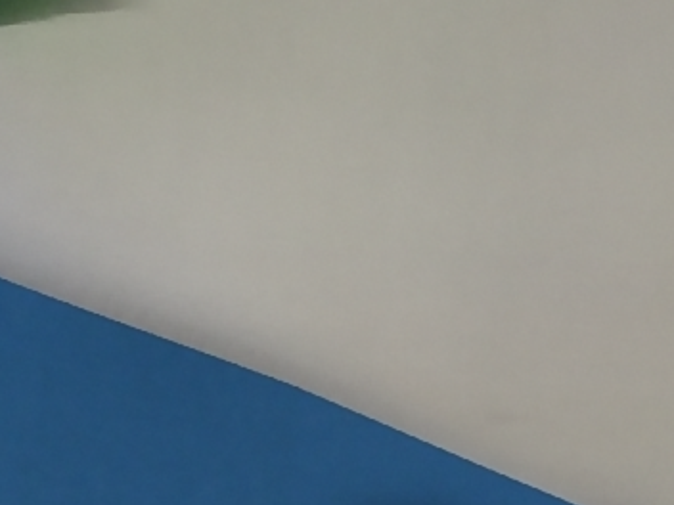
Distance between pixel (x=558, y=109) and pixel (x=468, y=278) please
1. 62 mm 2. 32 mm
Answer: 2
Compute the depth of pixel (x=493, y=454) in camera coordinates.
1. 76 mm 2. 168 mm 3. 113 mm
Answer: 3
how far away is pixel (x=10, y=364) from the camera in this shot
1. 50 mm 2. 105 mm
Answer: 2
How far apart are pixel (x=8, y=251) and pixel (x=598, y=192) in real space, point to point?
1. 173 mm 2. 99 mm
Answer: 2
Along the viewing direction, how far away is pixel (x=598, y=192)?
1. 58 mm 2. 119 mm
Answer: 2
